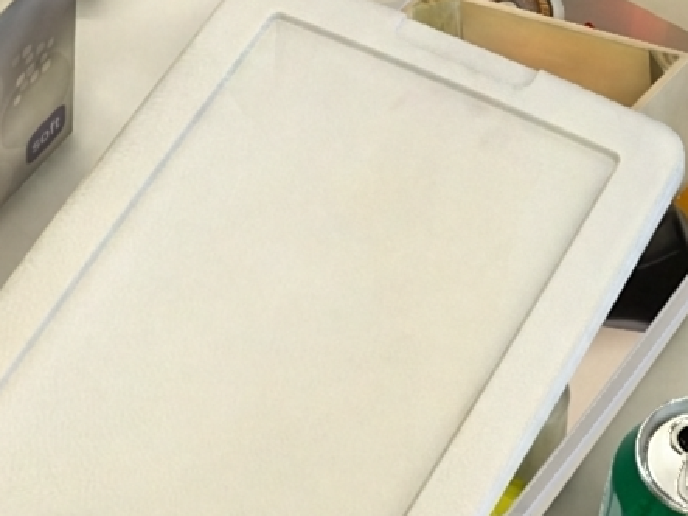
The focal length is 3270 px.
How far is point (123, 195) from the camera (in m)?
1.272
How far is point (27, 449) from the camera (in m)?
1.198
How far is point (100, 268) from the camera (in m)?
1.253
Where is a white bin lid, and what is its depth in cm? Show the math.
Position in the image: (260, 456)
Opposite edges: (43, 233), (493, 507)
Size in pixels = sqrt((493 - 43)^2 + (507 - 233)^2) = 527 px
True size: about 20.7 cm
Depth = focal length * true size / size in pixels = 3270 * 20.7 / 527 = 128.4 cm
